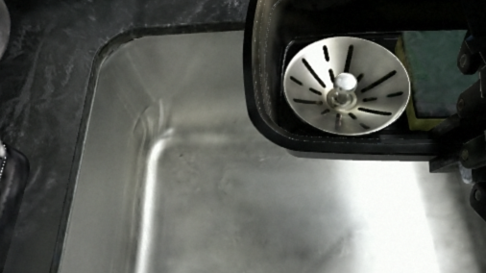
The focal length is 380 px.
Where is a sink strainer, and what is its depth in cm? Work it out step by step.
Pixel: (366, 87)
Edges: (282, 86), (410, 86)
Apparent span = 410 − 282 = 128 px
Physical span ≈ 8.4 cm
Depth = focal length × physical span / apparent span = 380 × 8.4 / 128 = 24.9 cm
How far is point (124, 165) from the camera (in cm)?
41.3
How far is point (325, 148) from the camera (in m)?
0.201
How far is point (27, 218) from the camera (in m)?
0.277
